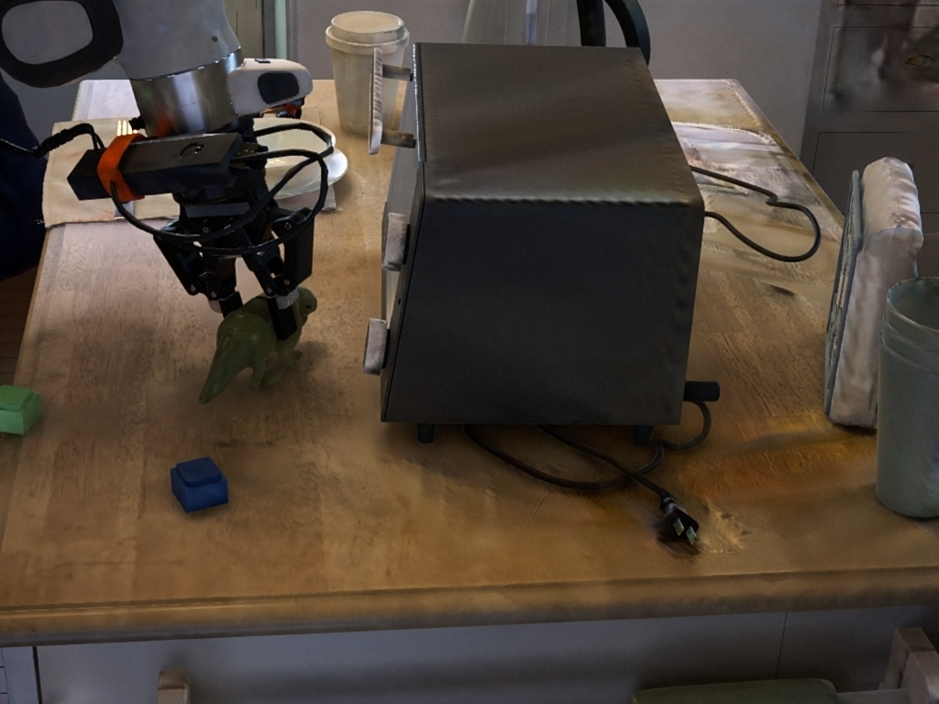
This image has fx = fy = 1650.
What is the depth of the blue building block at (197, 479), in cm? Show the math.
Real span ≈ 3.6 cm
Edges: (193, 460), (205, 508)
Span in the image = √((205 − 193)² + (508 − 460)²) = 49 px
Distance = focal length × real span ÷ span in the image = 1650 × 3.6 ÷ 49 = 121.2 cm
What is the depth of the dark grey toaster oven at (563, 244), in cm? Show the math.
Real span ≈ 23.0 cm
Edges: (381, 242), (701, 246)
Span in the image = √((701 − 381)² + (246 − 242)²) = 320 px
Distance = focal length × real span ÷ span in the image = 1650 × 23.0 ÷ 320 = 118.6 cm
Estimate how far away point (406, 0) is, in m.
2.784
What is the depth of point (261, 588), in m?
1.092
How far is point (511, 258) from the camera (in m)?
1.179
